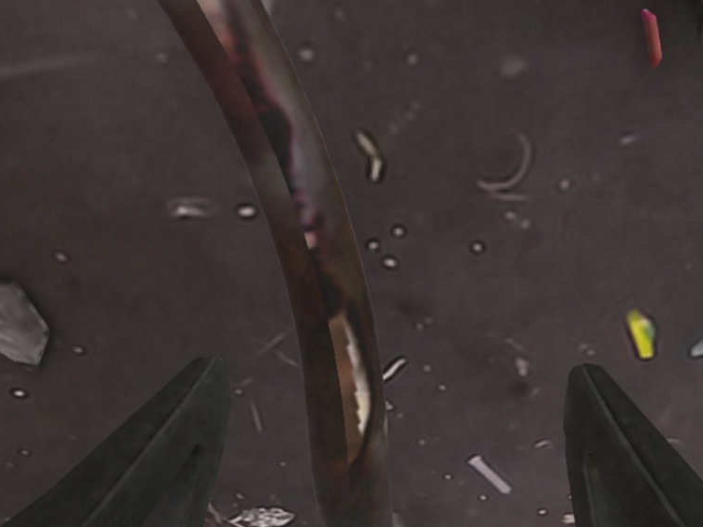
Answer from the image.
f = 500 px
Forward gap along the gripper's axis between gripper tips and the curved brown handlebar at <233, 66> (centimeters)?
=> 4.1 centimeters
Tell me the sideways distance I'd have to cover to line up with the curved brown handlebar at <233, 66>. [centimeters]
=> left 3.5 centimeters
